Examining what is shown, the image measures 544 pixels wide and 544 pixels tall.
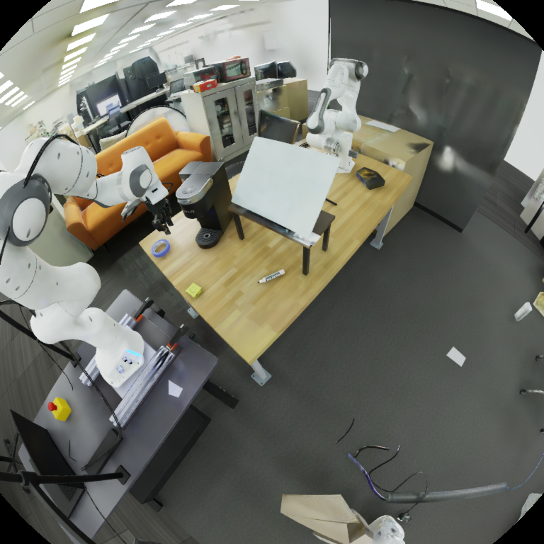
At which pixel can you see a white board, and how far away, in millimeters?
[297, 180], 797 millimeters

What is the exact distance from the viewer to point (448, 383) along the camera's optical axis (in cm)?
119.6

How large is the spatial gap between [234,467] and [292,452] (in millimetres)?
350

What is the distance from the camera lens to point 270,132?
5.806 ft

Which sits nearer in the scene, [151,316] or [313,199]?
[313,199]

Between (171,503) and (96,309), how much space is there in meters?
1.364

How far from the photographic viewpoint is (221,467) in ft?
3.518

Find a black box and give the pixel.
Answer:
(377, 182)

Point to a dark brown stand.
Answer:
(239, 211)

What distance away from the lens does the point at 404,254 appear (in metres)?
1.846

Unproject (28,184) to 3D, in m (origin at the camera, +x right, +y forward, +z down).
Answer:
(-0.363, 0.211, -0.131)

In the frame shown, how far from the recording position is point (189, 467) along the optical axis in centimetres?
106.5

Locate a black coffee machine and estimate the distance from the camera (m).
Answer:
(213, 185), 0.952 m

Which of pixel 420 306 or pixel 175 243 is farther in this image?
pixel 420 306

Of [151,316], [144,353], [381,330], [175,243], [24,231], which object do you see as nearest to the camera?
[24,231]

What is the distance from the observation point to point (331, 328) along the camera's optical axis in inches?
61.00

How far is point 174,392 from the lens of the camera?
2.332 feet

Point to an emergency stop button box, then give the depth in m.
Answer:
(57,410), 0.587 m

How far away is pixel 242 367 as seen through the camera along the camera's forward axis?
1.447 m

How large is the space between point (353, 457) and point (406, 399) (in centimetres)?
48.3

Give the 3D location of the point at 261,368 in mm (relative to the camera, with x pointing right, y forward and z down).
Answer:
(-57, 1191, 504)

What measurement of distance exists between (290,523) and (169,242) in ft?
5.670
